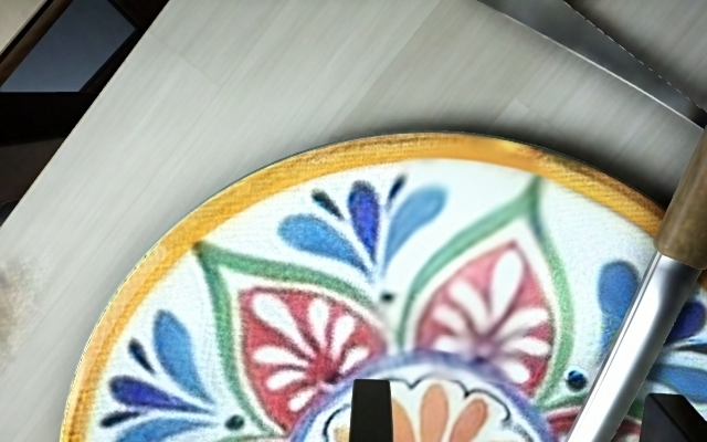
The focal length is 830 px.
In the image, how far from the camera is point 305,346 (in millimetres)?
303

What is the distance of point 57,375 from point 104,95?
10.8cm

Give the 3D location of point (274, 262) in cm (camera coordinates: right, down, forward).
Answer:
(-2.8, 1.4, 28.9)

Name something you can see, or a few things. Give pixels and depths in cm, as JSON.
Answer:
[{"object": "metal utensil", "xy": [569, 33], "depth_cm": 27.8}]

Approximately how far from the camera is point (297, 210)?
28.4 centimetres

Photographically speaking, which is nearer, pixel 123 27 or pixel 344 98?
pixel 344 98

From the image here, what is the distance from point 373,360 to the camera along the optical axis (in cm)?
30.3

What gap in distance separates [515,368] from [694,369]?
0.200ft

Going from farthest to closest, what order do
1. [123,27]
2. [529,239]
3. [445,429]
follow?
[123,27] → [445,429] → [529,239]

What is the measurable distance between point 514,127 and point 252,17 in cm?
10.0

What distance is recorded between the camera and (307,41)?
0.956 feet

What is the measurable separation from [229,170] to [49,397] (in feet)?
0.371

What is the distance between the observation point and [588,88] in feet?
0.950

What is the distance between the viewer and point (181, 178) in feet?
0.990

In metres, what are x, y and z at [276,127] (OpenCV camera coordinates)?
(-0.027, -0.033, 0.297)

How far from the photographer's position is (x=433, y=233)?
28.6 cm

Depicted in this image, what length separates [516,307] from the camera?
0.296 m
